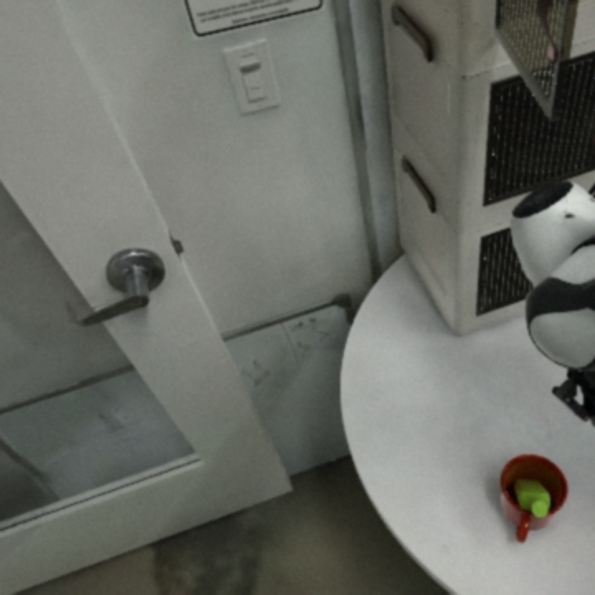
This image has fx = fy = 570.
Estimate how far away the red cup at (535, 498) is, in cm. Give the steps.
True span ~ 10.6 cm
Endpoints: (518, 456), (547, 525)
Span in pixels = sqrt((547 - 518)**2 + (525 - 456)**2) = 75 px
Depth = focal length * true span / span in pixels = 570 * 10.6 / 75 = 80.6 cm
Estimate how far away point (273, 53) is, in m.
0.935
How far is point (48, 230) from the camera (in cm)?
85.9
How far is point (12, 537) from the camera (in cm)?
141.5
